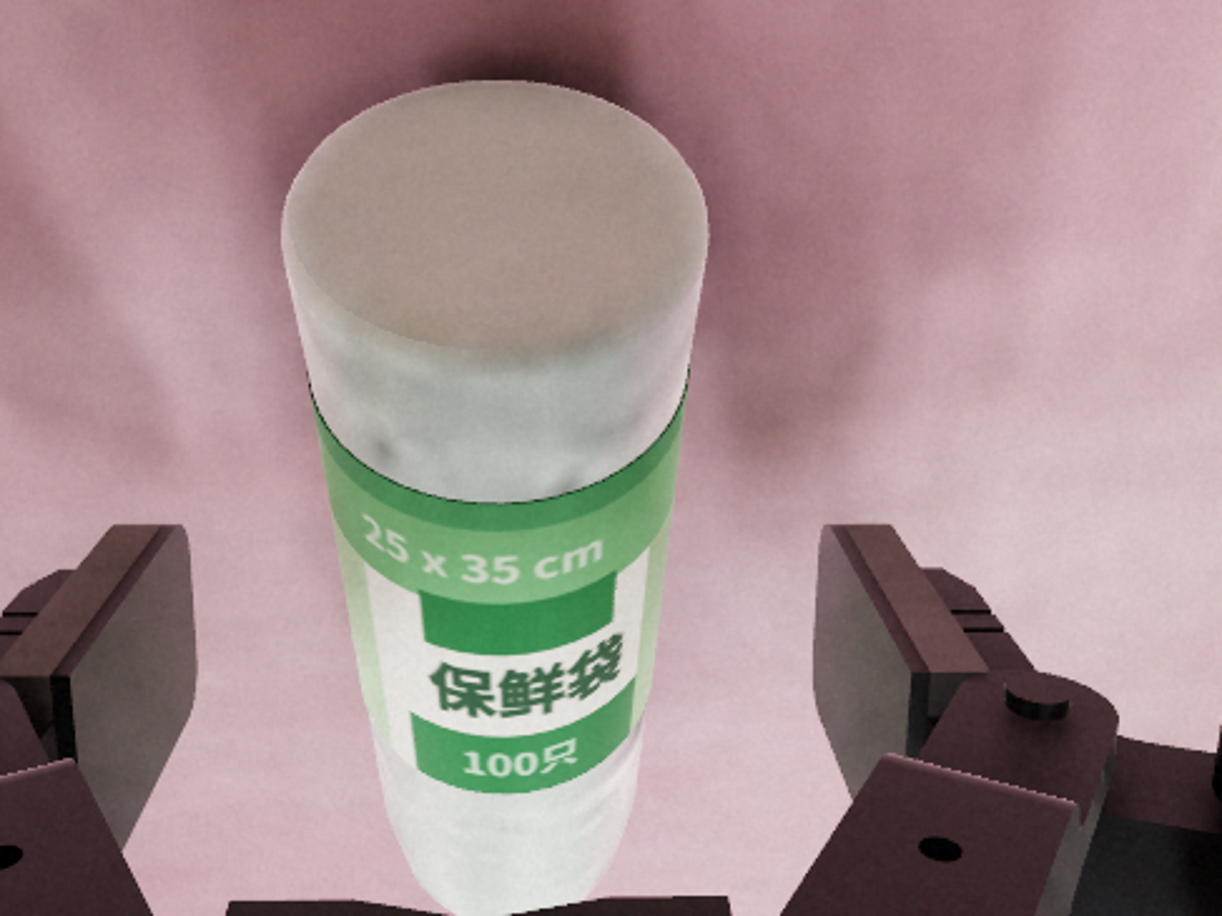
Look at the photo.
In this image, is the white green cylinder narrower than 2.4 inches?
yes
